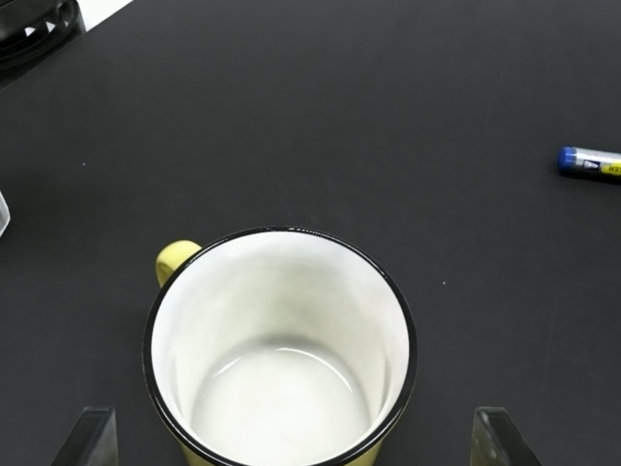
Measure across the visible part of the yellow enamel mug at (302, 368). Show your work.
Physical span: about 9.1 cm
Endpoints: (143, 368), (417, 368)
Span in the image = 417 - 143 = 274 px
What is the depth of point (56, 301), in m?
0.297
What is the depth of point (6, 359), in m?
0.271
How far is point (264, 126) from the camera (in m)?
0.417
